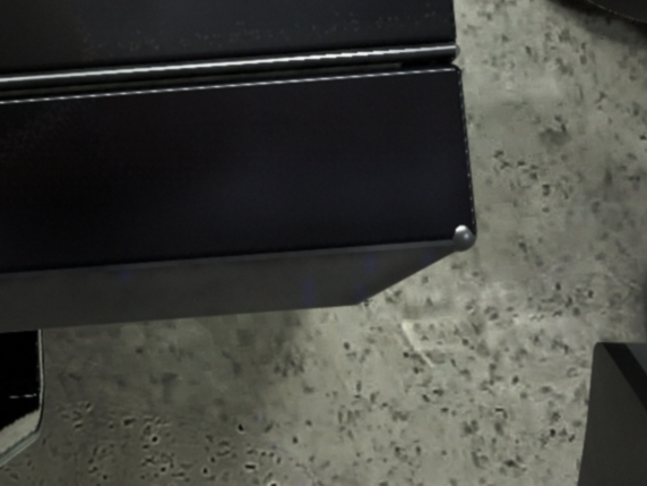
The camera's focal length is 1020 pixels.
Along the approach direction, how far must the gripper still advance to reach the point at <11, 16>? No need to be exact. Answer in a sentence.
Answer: The approach-axis offset between the TCP and the point at <11, 16> is 4cm.
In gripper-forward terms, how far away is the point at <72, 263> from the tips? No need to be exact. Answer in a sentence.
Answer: Projected onto the approach axis, the distance from the fingertips to the point at <72, 263> comes to 3cm.
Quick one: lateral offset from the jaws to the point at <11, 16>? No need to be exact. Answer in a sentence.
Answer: Measured sideways from the fingers, the position of the point at <11, 16> is 4cm left.
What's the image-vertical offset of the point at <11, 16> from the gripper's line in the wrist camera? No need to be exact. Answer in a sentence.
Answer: Seen from the wrist camera, the point at <11, 16> sits off the gripper axis vertically, at 3cm up.
